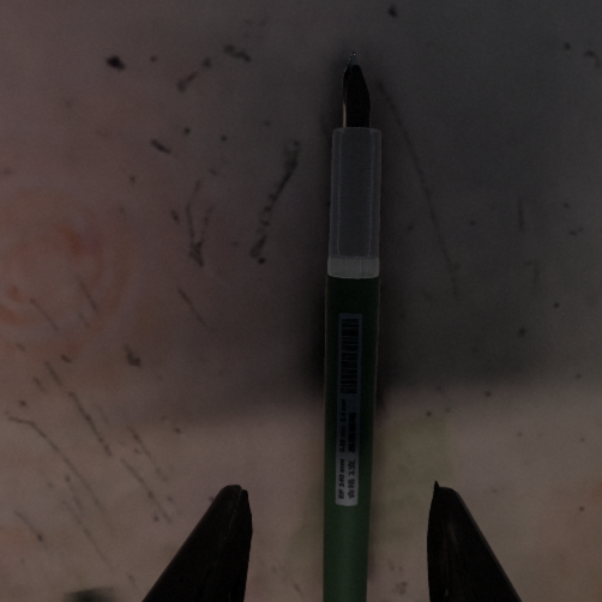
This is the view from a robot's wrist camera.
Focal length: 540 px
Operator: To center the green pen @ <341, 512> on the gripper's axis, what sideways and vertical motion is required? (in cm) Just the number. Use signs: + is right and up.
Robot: (-0.1, -1.9)
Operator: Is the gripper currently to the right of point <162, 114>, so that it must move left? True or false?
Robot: True.
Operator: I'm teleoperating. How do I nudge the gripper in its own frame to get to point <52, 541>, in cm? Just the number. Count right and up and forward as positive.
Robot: (-7.1, -3.5, +1.7)
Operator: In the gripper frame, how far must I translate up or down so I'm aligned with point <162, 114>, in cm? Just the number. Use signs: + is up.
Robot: +5.7
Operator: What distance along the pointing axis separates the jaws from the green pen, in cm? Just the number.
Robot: 1.5
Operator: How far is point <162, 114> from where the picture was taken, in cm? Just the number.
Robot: 11.9
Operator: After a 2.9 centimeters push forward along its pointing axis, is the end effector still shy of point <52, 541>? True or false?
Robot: False.
